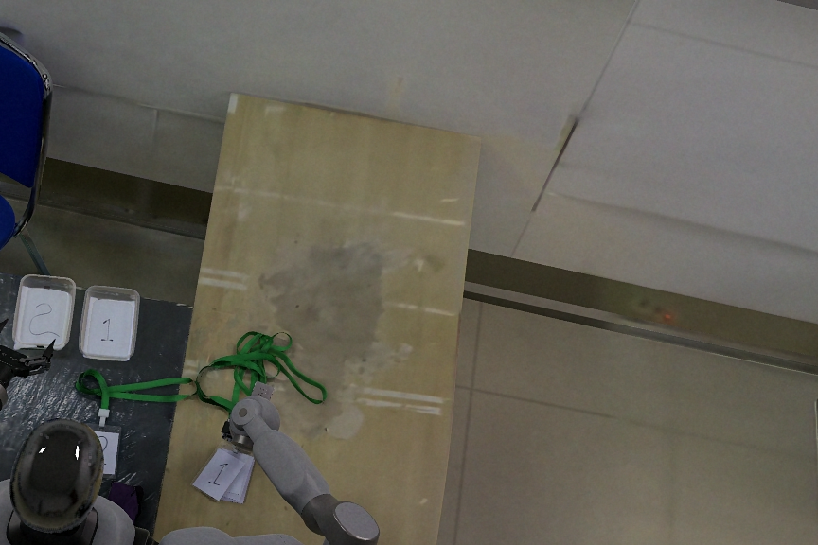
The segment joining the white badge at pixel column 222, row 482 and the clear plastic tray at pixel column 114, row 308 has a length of 47 cm.
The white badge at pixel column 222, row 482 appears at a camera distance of 350 cm.
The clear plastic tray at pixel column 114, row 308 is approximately 12 cm in width.
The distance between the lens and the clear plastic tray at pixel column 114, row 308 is 365 cm.
